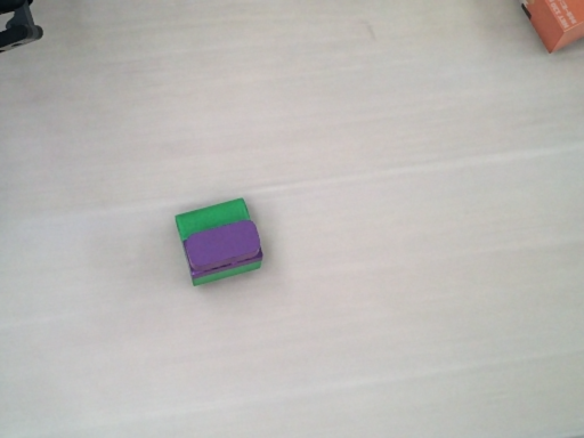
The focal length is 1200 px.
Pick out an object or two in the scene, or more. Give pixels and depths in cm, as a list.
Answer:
- purple toy block (211,258): 99.0 cm

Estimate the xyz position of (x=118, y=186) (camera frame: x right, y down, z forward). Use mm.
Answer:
(-157, -29, 1080)

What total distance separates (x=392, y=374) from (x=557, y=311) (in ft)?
0.528

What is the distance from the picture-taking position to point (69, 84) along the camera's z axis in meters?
1.099

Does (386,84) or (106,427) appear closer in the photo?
(106,427)

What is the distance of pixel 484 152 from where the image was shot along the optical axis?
3.641 feet

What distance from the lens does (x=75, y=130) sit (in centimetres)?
108.9

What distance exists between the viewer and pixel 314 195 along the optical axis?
1.090 m

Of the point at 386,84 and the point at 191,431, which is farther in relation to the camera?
the point at 386,84

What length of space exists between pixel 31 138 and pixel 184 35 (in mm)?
170

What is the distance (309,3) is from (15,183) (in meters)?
0.321

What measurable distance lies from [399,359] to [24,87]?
0.421 metres

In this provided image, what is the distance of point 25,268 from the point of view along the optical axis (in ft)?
3.471

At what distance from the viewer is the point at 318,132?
3.622 ft

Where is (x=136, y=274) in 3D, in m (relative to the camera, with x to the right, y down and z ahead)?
(-0.138, 0.049, 1.063)

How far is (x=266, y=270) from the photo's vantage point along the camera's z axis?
1071 mm

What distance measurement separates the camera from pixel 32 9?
1.113 m
